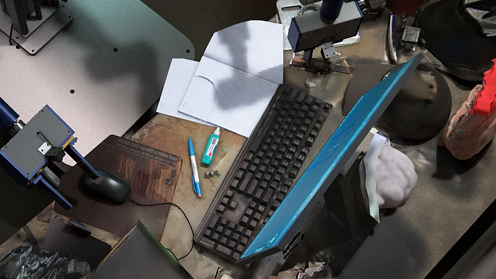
The white cloth at (x=390, y=168) is roughly 13 cm across.
The distance between the lens and the black keyboard at (x=295, y=132) is 206 cm.
Taking depth into account, the computer monitor at (x=339, y=216) and the black keyboard at (x=295, y=132) are 23 cm apart.
